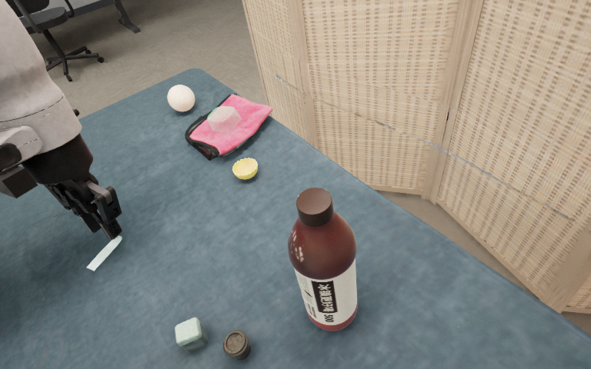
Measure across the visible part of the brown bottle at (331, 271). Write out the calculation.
Real size ≈ 5.8 cm
Opposite edges: (297, 277), (355, 267)
Apparent size = √((355 − 297)² + (277 − 267)²) = 59 px
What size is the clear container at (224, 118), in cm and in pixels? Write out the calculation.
Real size ≈ 6.2 cm
Opposite edges: (210, 125), (237, 112)
Apparent size = √((237 − 210)² + (125 − 112)²) = 30 px
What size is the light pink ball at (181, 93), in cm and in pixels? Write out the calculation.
Real size ≈ 6.2 cm
Opposite edges: (181, 84), (181, 111)
Apparent size = 111 − 84 = 27 px
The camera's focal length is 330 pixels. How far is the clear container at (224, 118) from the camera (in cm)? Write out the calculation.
Depth = focal length × real size / apparent size = 330 × 6.2 / 30 = 68.2 cm
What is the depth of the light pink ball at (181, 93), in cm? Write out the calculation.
Depth = focal length × real size / apparent size = 330 × 6.2 / 27 = 75.8 cm
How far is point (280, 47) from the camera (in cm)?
122.9
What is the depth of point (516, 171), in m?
0.94
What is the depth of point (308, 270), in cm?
29.0
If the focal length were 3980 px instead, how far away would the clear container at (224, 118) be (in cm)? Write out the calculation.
Depth = focal length × real size / apparent size = 3980 × 6.2 / 30 = 822.5 cm
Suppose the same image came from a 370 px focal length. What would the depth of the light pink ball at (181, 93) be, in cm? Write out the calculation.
Depth = focal length × real size / apparent size = 370 × 6.2 / 27 = 85.0 cm
